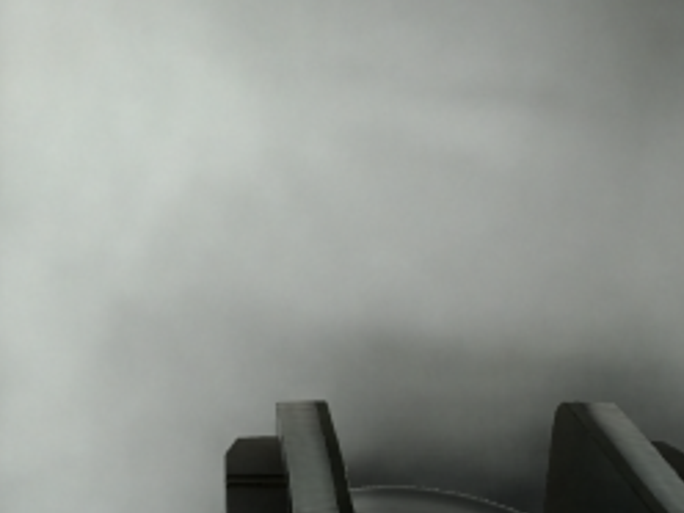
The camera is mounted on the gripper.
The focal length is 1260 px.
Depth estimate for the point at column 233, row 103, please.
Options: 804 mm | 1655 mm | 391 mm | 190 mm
190 mm
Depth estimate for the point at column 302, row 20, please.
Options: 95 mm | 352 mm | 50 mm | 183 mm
183 mm
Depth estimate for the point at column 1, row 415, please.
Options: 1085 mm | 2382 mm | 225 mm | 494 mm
225 mm
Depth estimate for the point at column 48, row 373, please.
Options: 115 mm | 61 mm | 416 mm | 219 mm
219 mm
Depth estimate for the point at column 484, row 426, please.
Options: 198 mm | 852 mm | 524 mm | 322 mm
198 mm
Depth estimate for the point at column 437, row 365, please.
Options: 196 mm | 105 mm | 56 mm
196 mm
